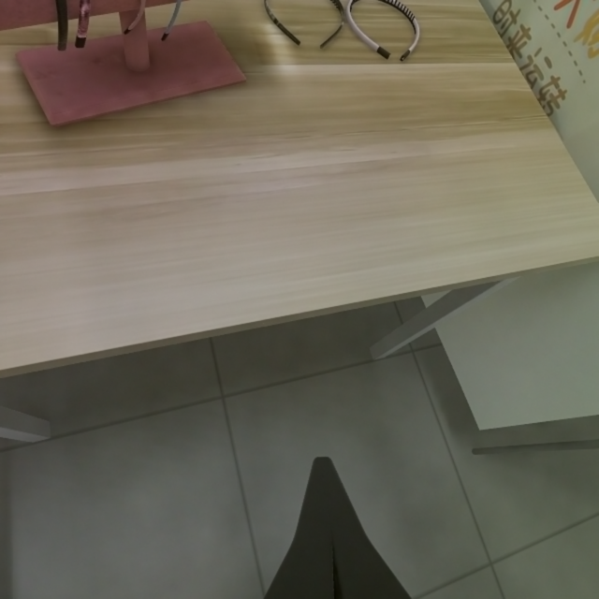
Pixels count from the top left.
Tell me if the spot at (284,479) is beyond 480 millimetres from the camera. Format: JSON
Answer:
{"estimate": true}
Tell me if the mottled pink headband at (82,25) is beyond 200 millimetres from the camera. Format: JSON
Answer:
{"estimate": true}
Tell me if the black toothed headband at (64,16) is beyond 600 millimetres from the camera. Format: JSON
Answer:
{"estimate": false}
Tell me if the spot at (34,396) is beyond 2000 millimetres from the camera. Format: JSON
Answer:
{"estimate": false}
